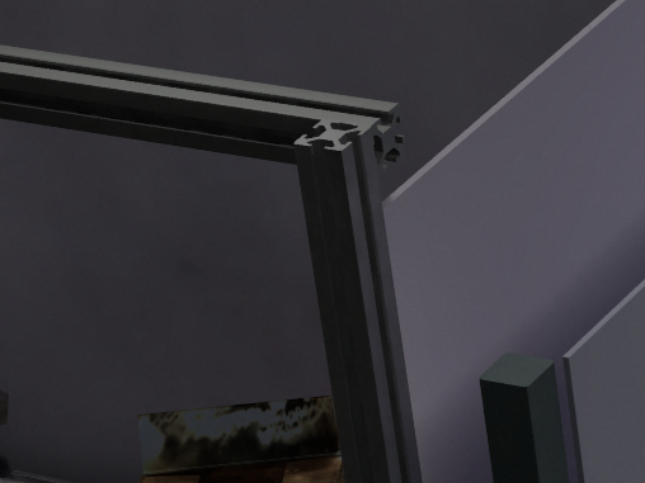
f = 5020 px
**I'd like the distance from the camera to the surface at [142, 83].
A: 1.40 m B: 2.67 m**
B

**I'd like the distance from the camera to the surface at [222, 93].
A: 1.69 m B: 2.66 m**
B

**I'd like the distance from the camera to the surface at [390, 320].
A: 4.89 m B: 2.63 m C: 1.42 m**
B

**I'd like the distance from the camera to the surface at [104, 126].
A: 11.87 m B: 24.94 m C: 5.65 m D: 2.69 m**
D

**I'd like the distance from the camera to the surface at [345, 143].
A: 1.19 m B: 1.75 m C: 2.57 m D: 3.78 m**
C

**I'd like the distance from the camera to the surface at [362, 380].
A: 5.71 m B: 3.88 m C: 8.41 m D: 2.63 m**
D

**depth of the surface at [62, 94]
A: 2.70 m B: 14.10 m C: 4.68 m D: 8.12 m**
A

